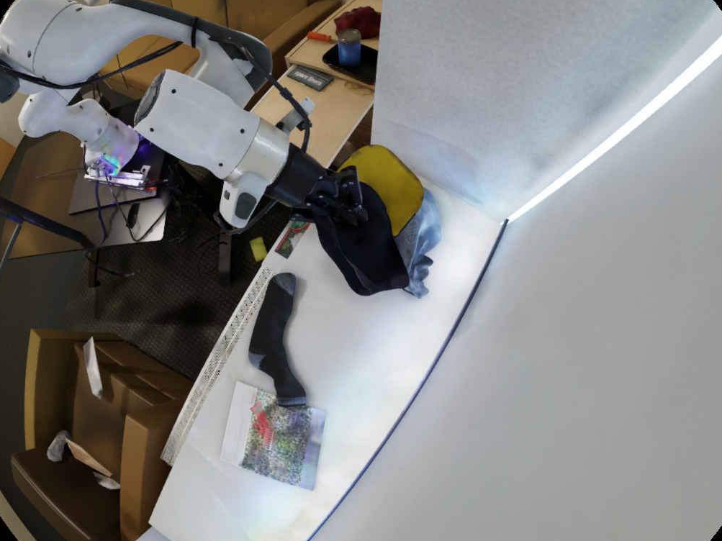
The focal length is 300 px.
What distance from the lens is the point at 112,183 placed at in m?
0.712

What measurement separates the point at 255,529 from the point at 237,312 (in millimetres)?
626

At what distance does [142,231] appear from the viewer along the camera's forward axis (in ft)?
2.400

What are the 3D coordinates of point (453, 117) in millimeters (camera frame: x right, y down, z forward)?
(167, -277, 485)

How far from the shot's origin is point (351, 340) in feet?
2.160

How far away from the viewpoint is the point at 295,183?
35.1cm

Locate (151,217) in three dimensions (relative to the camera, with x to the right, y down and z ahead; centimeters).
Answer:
(-61.8, -15.5, 74.0)

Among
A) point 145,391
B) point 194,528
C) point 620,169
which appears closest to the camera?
point 620,169

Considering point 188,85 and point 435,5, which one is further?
point 435,5

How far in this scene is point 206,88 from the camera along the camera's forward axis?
247mm

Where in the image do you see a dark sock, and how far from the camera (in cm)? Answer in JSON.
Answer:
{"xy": [264, 352], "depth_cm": 62.9}

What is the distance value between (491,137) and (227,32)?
452 mm

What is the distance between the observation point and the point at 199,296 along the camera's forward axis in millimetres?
1439

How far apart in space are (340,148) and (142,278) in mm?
1407

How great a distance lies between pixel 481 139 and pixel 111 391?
1.471 metres

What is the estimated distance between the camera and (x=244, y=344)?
651 mm

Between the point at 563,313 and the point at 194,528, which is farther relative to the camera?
the point at 194,528

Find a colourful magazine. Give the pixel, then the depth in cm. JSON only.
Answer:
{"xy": [262, 434], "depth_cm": 61.0}

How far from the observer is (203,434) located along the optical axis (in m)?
0.606
